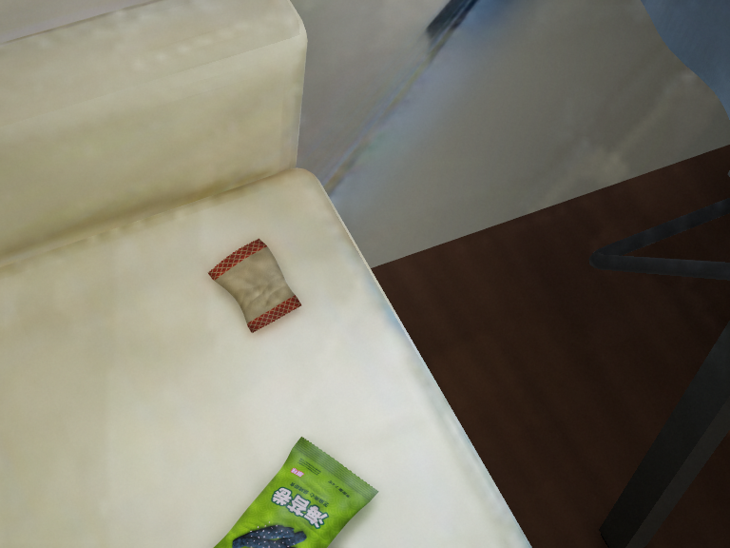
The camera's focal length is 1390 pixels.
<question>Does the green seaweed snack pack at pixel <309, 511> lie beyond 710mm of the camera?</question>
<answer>Yes</answer>
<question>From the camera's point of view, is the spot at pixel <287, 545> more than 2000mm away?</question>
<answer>No</answer>
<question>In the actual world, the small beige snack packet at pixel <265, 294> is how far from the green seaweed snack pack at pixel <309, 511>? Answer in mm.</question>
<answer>213</answer>
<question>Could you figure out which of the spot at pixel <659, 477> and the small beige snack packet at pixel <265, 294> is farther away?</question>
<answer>spot at pixel <659, 477></answer>
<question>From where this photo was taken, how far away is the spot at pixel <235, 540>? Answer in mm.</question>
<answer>1112</answer>
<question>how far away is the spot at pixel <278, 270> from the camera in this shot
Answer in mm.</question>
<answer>1257</answer>
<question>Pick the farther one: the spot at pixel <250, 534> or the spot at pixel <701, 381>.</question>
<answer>spot at pixel <701, 381></answer>
